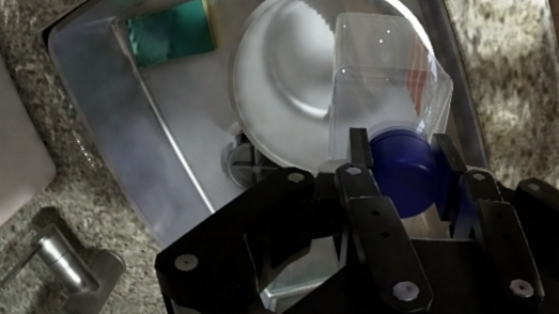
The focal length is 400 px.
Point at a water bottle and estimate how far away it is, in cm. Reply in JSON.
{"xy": [384, 57], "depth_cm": 20.2}
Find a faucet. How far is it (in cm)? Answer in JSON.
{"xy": [96, 289], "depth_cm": 36.2}
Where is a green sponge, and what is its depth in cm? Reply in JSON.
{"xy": [177, 40], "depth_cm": 46.0}
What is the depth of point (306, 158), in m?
0.408
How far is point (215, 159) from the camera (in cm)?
54.2
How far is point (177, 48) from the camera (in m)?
0.464
